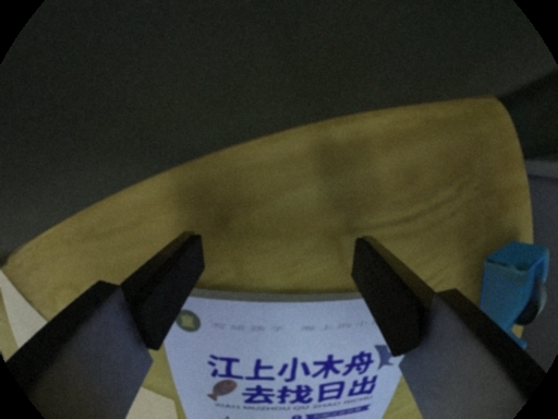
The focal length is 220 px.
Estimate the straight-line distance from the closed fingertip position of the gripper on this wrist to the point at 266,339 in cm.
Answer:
5.1

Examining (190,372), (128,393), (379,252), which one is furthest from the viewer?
(190,372)

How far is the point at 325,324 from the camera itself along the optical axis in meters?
0.094

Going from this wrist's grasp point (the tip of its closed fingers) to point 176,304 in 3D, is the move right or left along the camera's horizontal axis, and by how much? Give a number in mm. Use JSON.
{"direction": "left", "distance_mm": 28}

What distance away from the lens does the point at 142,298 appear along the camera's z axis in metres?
0.037

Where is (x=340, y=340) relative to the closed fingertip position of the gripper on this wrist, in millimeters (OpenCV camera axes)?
(32, 51, 18)

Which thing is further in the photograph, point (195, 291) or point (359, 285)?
point (195, 291)

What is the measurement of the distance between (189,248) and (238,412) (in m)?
0.121

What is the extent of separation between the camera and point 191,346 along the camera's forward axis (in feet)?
0.300

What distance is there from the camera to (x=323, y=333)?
0.094 m

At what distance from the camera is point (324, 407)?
0.095m

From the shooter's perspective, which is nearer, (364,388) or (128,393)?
(128,393)

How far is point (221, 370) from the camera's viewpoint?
0.303 feet

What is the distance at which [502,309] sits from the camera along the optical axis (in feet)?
0.260

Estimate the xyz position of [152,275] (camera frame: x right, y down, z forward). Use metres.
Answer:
(-0.031, 0.016, 0.045)

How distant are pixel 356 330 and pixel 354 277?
4.5 centimetres

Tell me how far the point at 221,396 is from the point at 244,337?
5.2cm

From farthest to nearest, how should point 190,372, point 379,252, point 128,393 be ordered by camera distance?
point 190,372 → point 379,252 → point 128,393

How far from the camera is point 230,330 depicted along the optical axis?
0.092 meters

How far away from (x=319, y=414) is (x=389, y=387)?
0.163 ft

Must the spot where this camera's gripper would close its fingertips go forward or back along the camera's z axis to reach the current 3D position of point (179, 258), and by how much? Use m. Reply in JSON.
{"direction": "back", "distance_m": 0.021}

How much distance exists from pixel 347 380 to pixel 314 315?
0.180 feet

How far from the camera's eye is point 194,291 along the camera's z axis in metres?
0.098

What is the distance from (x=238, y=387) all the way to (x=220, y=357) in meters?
0.026

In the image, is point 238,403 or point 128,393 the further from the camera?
point 238,403

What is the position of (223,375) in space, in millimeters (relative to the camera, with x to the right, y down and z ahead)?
(-30, 92, 92)

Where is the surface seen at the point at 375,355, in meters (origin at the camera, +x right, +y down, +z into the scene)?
(0.055, 0.083, 0.096)
